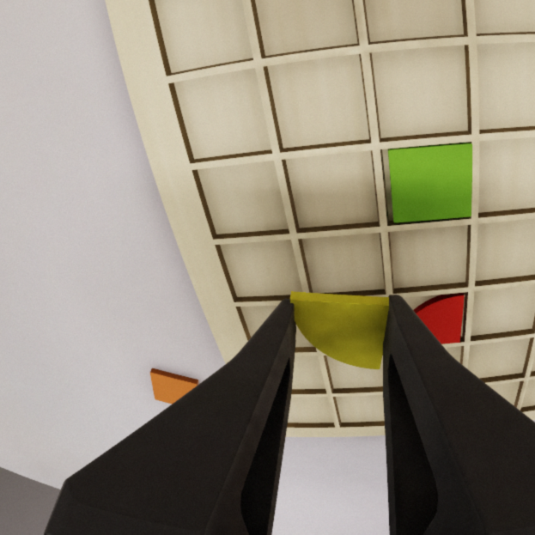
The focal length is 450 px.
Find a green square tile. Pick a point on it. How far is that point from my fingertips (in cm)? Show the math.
Where the fingertips would meet: at (340, 315), depth ≈ 11.4 cm
Green square tile: at (446, 173), depth ≈ 13.0 cm
Ahead = object depth − fingertip depth = 13.0 − 11.4 = 1.6 cm
Right of the fingertips ≈ 3.2 cm
Down from the fingertips ≈ -3.7 cm
Total distance = √(ahead² + right² + down²) = √(1.6² + 3.2² + (-3.7)²) = 5.1 cm
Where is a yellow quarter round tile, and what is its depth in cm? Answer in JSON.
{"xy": [350, 327], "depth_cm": 11.0}
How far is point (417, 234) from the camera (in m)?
0.144
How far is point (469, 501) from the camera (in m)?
0.042
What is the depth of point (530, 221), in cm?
13.8
